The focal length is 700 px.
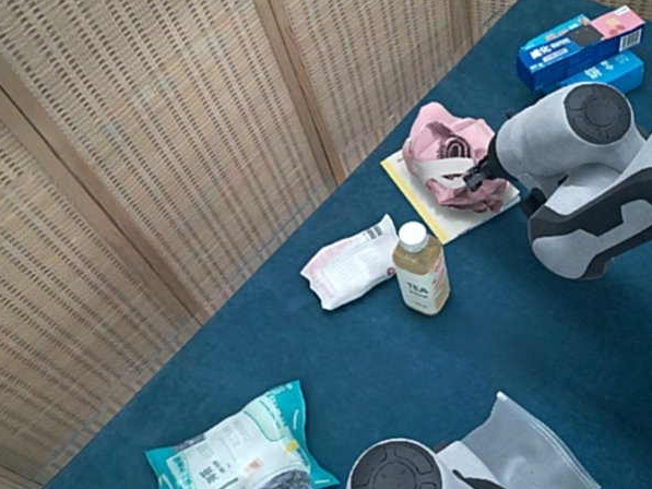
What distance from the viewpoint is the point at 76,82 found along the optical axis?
1.12 m

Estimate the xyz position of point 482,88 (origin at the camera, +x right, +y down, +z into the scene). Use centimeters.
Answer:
(28.6, -28.5, 126.6)

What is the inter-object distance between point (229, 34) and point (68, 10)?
1.063 ft

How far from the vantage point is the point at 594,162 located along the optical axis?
2.532ft

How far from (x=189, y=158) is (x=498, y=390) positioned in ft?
2.47

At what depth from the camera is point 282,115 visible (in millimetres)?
1512

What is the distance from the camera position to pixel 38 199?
118.6 cm

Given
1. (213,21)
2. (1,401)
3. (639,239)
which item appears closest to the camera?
(639,239)

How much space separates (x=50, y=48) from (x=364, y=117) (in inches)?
32.89

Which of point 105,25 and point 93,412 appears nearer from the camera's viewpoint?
point 105,25

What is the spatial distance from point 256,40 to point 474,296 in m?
0.67

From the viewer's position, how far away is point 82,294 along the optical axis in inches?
53.74

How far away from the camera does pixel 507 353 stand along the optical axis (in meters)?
0.99

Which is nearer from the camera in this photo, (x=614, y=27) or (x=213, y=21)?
(x=614, y=27)

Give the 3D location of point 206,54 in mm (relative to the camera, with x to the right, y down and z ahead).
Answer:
(-220, -352, 1282)

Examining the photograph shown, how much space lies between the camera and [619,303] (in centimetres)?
98.9

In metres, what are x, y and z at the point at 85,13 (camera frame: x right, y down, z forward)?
(-0.373, -0.359, 1.077)

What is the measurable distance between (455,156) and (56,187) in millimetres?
675

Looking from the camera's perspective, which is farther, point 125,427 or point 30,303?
point 30,303

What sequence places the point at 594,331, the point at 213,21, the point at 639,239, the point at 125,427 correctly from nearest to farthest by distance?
the point at 639,239 < the point at 594,331 < the point at 125,427 < the point at 213,21

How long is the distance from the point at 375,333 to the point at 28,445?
877 mm

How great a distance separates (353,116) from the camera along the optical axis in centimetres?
169.1

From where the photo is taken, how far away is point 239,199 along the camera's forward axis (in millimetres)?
1547
